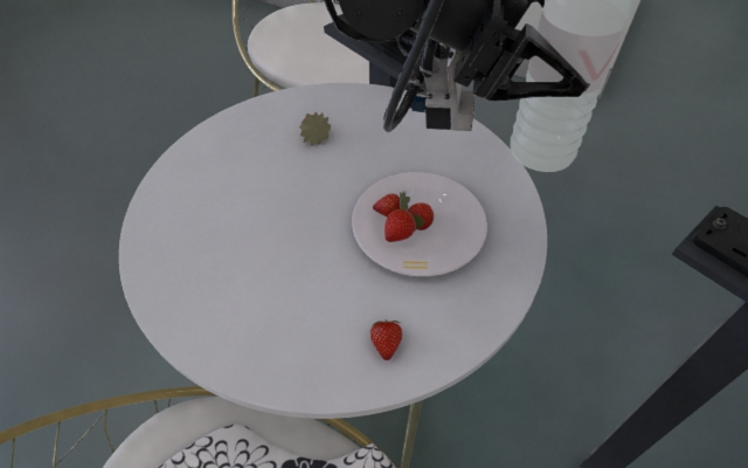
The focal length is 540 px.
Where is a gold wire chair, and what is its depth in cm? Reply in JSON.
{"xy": [60, 417], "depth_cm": 63.3}
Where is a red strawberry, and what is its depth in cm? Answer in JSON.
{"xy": [313, 131], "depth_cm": 72.2}
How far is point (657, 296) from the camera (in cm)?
138.8
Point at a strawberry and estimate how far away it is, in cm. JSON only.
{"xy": [394, 229], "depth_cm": 60.2}
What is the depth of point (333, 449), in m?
0.68
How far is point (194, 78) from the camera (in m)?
1.96
